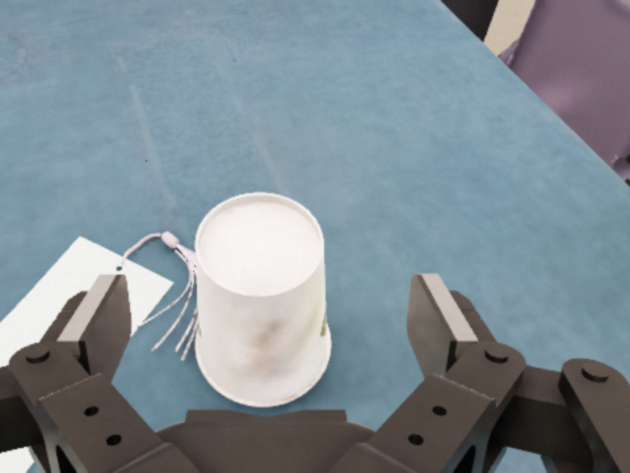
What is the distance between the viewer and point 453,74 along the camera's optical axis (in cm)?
45.2

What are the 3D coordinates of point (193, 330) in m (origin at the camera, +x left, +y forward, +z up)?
(0.066, 0.291, -0.051)

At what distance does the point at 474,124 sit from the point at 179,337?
0.883ft

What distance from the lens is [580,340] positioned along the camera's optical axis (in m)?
0.312

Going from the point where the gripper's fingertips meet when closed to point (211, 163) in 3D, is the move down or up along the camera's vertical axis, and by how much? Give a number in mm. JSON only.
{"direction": "up", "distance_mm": 68}

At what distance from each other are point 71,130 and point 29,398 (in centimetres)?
32.5

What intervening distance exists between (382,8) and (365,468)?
0.494 meters

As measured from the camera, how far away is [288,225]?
234mm

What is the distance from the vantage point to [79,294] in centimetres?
14.9

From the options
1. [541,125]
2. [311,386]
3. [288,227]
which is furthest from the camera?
[541,125]

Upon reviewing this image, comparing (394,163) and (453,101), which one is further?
(453,101)

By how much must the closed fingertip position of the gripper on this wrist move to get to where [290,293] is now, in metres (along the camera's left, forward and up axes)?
(-0.005, 0.042, -0.005)

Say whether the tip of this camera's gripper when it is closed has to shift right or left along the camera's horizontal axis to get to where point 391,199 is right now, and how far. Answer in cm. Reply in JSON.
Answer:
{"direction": "right", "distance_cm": 6.5}

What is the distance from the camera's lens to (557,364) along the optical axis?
302 mm

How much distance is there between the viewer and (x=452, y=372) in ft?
0.381

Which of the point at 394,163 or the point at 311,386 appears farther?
the point at 394,163

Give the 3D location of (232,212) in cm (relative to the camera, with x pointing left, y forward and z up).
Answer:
(3.6, 23.6, 1.1)

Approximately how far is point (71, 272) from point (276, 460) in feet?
0.844

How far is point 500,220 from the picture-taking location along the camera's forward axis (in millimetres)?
361

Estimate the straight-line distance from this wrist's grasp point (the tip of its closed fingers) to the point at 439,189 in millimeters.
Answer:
231

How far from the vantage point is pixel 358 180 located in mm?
373

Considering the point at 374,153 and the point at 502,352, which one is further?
the point at 374,153

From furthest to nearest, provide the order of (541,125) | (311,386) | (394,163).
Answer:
(541,125), (394,163), (311,386)

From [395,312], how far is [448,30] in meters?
0.295

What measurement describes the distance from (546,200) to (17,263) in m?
0.341

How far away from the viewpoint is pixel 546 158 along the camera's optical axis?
0.399 metres

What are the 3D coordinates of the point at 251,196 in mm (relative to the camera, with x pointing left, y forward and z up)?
(28, 237, 18)
